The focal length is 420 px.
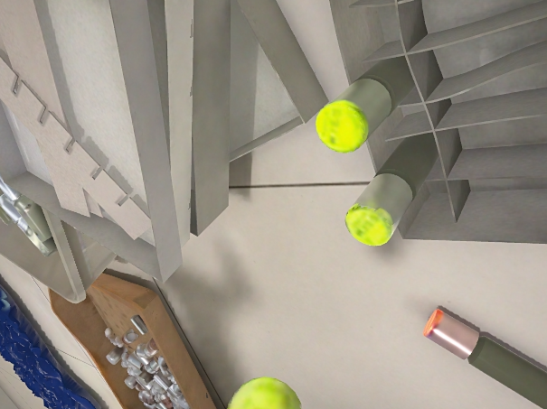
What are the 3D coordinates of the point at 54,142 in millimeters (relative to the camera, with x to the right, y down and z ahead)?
(-125, -36, 240)

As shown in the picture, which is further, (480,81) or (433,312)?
(433,312)

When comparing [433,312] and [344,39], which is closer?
[344,39]

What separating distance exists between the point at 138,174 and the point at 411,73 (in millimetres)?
147

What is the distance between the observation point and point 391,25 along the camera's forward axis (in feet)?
0.651

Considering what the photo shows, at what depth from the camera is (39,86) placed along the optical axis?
0.724 ft

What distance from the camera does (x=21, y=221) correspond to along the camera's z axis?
398mm

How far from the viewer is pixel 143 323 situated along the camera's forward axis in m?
0.573

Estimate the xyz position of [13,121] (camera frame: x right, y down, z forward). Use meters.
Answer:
(-0.173, -0.055, 0.278)

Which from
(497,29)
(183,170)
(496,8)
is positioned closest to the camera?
(497,29)

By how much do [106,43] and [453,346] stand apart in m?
0.256

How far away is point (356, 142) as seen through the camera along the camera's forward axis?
150mm

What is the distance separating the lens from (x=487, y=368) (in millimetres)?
259

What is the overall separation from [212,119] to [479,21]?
134 millimetres

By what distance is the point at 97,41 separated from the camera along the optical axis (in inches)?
7.43

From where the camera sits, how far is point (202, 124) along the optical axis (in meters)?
0.222

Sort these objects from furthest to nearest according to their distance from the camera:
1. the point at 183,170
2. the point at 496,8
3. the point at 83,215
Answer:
the point at 83,215 > the point at 183,170 > the point at 496,8

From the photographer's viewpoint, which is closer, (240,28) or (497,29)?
(497,29)

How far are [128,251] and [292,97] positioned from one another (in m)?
0.137

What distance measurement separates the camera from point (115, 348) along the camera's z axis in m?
0.675

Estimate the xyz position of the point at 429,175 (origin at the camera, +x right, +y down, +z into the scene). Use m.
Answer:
(0.073, -0.014, 0.201)

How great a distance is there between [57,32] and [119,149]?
6.3 cm

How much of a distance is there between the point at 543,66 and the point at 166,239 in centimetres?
19.5
